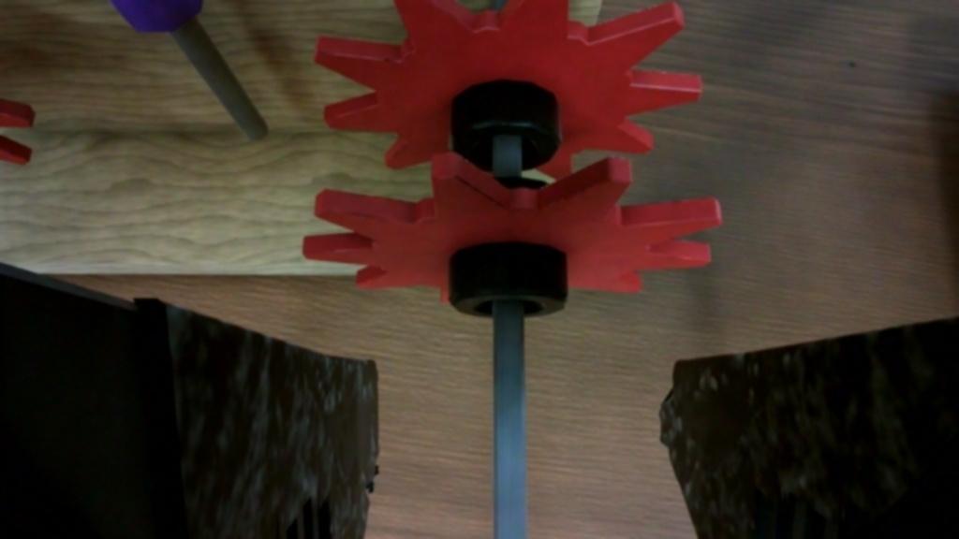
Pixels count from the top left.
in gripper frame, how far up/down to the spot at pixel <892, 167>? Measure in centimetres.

3.3 centimetres up

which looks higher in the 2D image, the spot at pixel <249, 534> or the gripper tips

The gripper tips

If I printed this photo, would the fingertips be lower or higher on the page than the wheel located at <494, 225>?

Lower

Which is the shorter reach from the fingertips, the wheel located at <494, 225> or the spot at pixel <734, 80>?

The wheel located at <494, 225>

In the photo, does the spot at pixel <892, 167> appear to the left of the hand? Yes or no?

No

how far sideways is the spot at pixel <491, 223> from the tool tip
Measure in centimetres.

0.5 centimetres to the left

